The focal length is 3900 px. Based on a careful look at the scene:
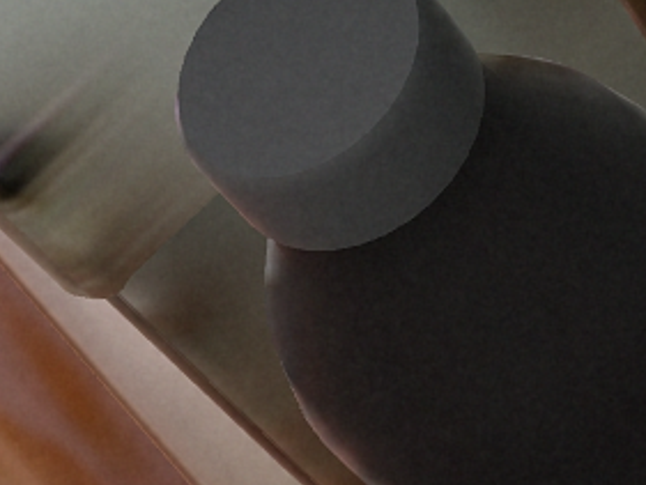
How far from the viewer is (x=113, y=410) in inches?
48.25

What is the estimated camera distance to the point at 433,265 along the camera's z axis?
1.590 ft

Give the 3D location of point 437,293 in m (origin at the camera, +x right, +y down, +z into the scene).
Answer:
(0.014, 0.006, 0.487)

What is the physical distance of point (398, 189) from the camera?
0.472 m

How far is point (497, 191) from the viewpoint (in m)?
0.485

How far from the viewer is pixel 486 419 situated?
0.495 meters

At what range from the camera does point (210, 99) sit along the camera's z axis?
479 millimetres

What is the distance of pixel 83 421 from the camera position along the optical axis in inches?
48.38

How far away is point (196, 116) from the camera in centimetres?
47.9

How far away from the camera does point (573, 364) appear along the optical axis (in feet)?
1.615
